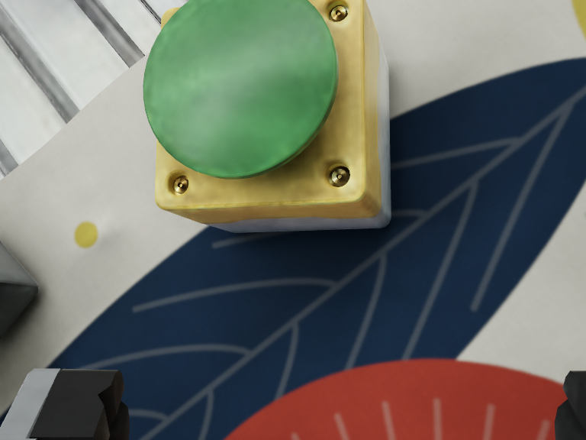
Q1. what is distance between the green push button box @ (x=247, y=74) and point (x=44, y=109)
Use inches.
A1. around 6.5 inches

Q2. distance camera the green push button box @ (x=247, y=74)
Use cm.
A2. around 19.2 centimetres

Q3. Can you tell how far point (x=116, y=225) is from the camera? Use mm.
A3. around 299 millimetres

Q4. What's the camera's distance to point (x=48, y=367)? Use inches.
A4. around 11.7 inches

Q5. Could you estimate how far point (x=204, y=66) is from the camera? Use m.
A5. around 0.196 metres

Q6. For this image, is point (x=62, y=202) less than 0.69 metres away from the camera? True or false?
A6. true

